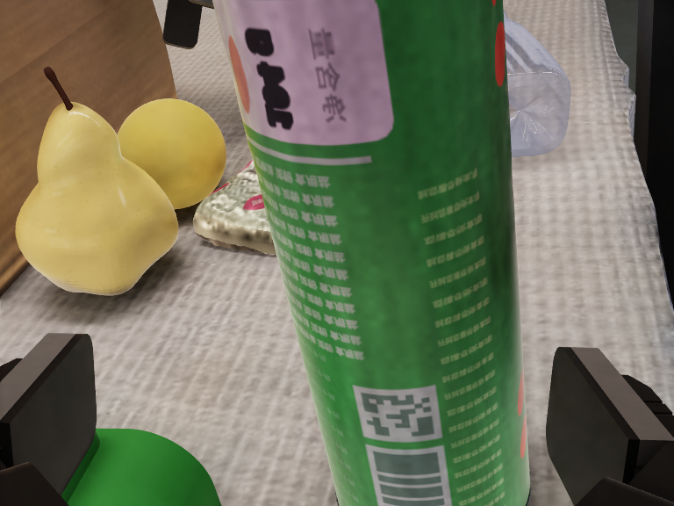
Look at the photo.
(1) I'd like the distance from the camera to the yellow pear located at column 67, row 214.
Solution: 36.7 centimeters
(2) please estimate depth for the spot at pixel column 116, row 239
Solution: 37.0 centimeters
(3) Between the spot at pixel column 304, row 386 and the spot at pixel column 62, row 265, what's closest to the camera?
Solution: the spot at pixel column 304, row 386
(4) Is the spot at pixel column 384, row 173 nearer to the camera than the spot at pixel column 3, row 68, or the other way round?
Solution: the spot at pixel column 384, row 173
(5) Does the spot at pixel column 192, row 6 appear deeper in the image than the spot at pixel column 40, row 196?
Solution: yes
